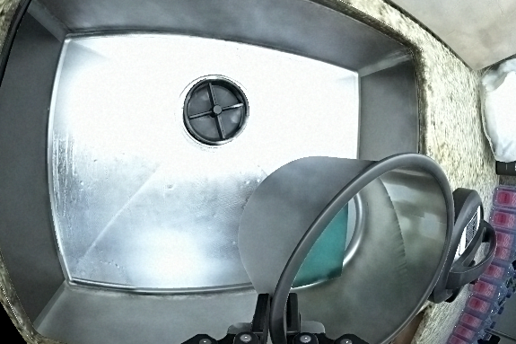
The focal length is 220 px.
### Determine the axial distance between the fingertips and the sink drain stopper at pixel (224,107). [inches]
6.1

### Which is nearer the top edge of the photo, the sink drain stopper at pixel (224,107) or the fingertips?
the sink drain stopper at pixel (224,107)

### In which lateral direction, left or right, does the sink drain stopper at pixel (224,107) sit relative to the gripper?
left

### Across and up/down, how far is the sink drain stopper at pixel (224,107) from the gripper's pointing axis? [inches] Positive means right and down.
[-2.8, -6.1]

